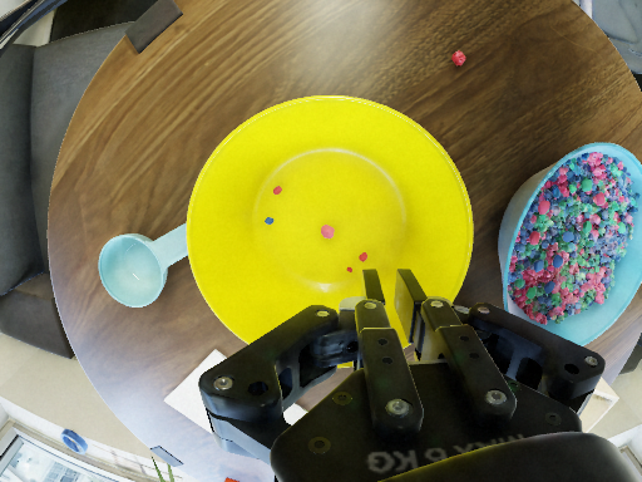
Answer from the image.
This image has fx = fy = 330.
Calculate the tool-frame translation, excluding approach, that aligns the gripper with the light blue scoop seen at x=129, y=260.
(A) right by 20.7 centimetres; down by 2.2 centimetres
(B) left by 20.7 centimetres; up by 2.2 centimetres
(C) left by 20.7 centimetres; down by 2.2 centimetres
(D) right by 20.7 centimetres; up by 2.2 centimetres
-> C
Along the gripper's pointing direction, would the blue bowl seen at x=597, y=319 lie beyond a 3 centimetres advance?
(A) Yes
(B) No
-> A
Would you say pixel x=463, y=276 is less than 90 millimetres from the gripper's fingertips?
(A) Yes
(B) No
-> A
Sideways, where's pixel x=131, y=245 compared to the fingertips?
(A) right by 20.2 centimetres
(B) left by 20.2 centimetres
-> B
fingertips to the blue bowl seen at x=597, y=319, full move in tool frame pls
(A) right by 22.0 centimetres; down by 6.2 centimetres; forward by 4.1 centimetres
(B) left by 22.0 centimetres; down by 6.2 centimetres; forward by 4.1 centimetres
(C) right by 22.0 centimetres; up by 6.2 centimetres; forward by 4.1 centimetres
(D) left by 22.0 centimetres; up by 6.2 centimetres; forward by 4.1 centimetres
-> A
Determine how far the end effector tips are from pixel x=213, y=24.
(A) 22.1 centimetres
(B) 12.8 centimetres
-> A
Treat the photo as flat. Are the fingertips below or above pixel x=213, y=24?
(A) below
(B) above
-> A
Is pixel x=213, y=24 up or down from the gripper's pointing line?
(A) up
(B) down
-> A
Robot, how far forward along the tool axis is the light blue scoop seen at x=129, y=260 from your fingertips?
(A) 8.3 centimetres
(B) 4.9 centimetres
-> A
